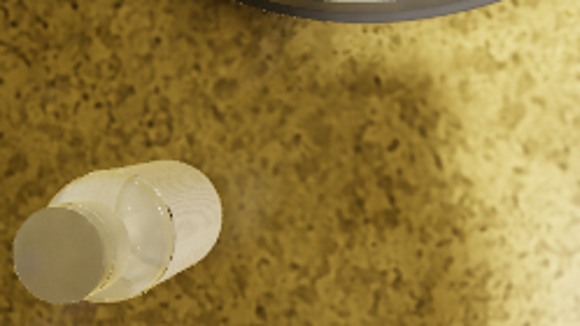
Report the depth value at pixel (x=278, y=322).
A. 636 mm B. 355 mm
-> B
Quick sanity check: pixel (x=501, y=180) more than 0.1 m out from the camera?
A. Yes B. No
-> A
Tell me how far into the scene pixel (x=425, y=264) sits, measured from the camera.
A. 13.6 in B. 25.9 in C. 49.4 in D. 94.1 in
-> A
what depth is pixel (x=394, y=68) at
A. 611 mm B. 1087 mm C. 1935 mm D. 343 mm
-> D
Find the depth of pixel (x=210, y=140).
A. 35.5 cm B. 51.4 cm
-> A
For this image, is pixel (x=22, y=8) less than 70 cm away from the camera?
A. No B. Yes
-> B
